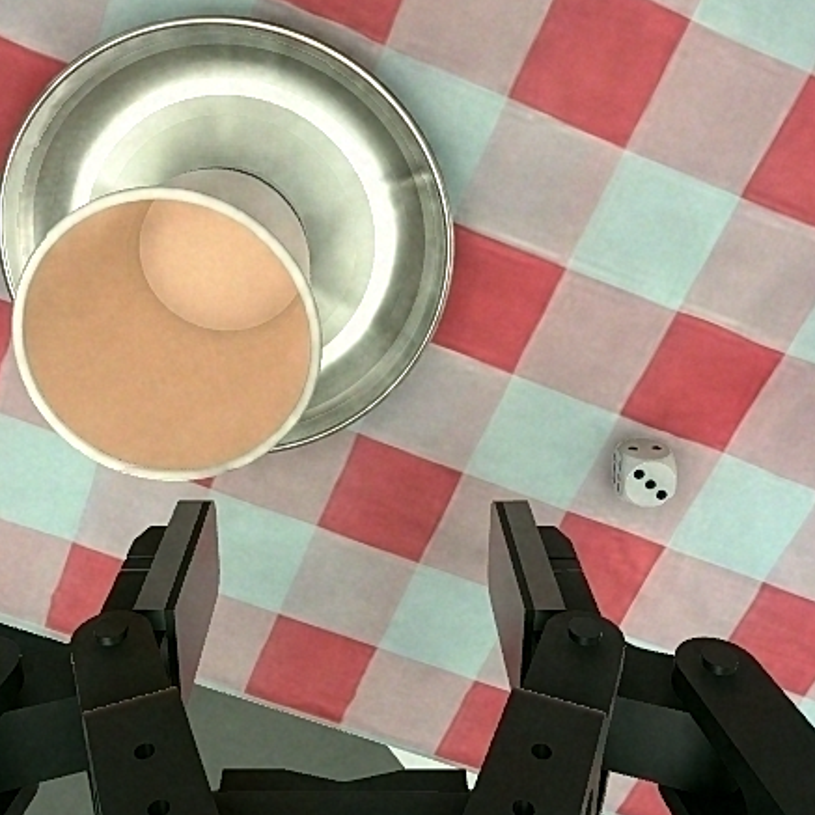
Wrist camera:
> Can I get the width of the white paper cup near (x=198, y=372)?
(A) 3.4 cm (B) 7.0 cm
(B) 7.0 cm
> Tell me how wide the white die near (x=646, y=459) is.
(A) 4.3 cm (B) 2.1 cm
(B) 2.1 cm
